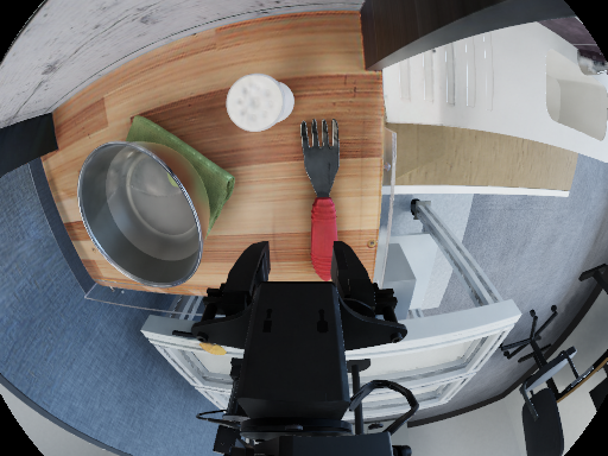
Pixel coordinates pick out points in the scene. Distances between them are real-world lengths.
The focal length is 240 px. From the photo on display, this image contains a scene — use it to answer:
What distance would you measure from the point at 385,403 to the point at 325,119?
684 millimetres

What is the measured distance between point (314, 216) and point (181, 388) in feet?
2.26

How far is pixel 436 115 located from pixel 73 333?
56.3 centimetres

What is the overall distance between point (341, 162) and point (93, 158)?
182mm

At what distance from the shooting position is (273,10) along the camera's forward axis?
0.11 metres

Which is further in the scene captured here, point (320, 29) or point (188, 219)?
point (188, 219)

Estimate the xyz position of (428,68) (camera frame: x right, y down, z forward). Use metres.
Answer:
(0.088, -0.114, 0.127)

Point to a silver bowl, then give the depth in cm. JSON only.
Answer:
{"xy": [143, 195], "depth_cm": 18.0}

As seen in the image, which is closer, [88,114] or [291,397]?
[291,397]

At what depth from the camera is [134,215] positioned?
0.620 feet

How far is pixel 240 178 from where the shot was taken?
0.583 ft

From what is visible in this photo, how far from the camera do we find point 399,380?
0.40m

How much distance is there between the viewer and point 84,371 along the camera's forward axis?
0.24 meters

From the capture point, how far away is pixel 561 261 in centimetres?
88.2

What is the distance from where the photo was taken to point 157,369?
444 mm

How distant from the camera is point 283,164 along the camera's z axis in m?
0.17

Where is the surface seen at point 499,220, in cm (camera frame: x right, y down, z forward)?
(83.7, -3.3, 78.2)

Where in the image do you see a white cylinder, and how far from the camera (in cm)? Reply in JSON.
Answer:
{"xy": [253, 113], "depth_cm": 10.7}

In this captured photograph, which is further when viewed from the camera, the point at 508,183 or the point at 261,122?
the point at 508,183

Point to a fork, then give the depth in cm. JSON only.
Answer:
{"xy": [318, 172], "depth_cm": 16.9}
